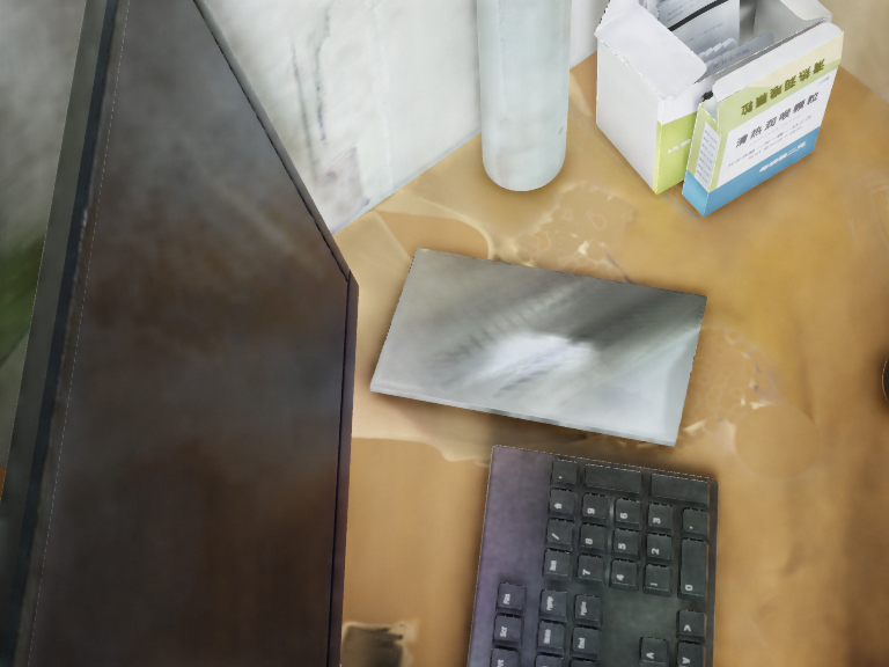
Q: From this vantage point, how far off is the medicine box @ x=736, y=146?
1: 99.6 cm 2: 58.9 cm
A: 1
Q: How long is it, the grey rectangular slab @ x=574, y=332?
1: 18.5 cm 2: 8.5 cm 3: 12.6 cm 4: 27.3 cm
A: 1
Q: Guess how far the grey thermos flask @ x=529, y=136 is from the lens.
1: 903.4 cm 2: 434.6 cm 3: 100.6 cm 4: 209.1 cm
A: 3
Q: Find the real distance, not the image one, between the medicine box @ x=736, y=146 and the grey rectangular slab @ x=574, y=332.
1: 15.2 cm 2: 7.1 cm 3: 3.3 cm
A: 1
